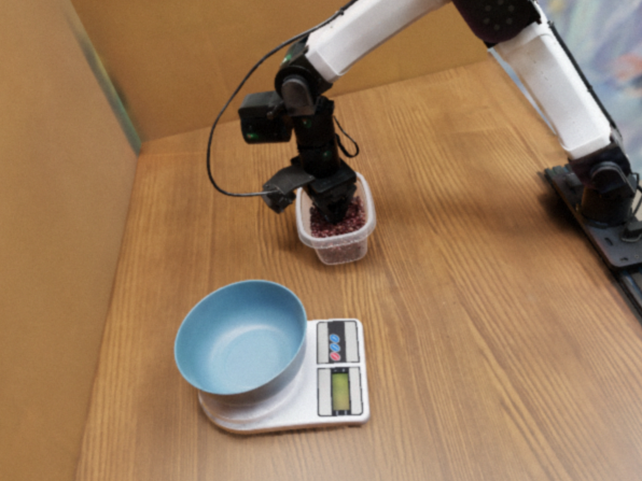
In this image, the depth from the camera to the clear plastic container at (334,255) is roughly 33.4 in.
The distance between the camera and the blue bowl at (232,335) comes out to 29.8 in.
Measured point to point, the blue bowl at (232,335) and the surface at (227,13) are 26.0 in apart.
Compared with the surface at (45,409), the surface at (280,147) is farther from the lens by 17.7 in.
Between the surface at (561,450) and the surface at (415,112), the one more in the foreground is the surface at (561,450).
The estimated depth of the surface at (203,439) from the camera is 27.8 in.
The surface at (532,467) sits 23.9 in from the camera.
